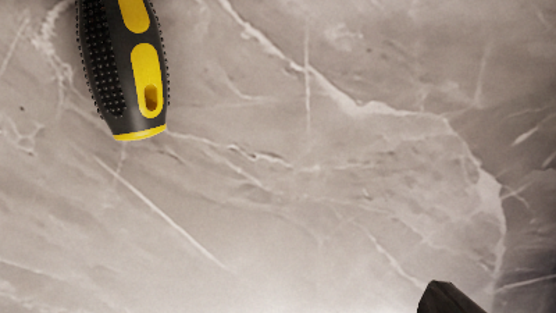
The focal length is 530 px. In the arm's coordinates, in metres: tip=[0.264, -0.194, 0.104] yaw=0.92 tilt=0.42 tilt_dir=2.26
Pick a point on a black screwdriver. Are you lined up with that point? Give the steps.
Black screwdriver: at (124, 13)
Where the gripper would land: (149, 173)
Gap right in the image ~ -0.007 m
Gap up in the image ~ 0.056 m
Image right, in the arm's axes = (cos(yaw), sin(yaw)) = (cos(0.92), sin(0.92)) = (0.606, 0.796)
Image up, in the arm's axes = (-sin(yaw), cos(yaw)) = (-0.796, 0.606)
Move = gap right * image right + gap up * image up = -0.007 * (0.606, 0.796) + 0.056 * (-0.796, 0.606) = (-0.049, 0.028) m
Target = tip + move = (0.264, -0.194) + (-0.049, 0.028) = (0.215, -0.166) m
Length of the move = sqrt((-0.049)**2 + 0.028**2) = 0.056 m
Lined up (within 0.02 m)? 0.056 >= 0.02, so no
